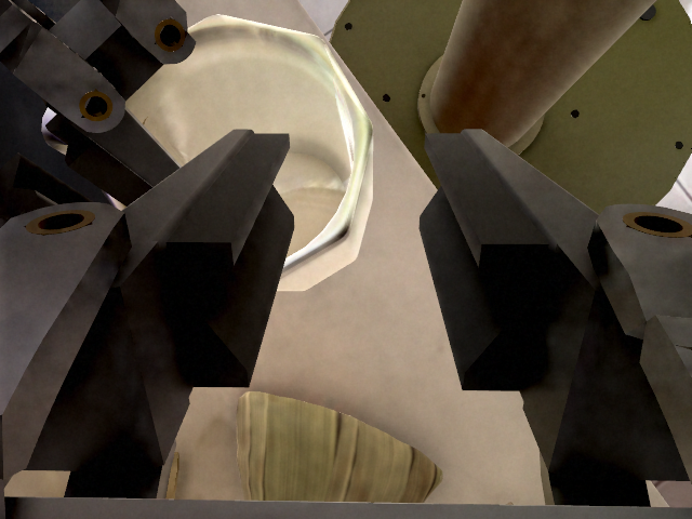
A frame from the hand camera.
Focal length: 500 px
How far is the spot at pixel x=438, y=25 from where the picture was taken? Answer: 77.6 cm
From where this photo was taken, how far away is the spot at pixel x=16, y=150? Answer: 29.6 cm
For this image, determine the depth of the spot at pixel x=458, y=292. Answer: 7.7 cm
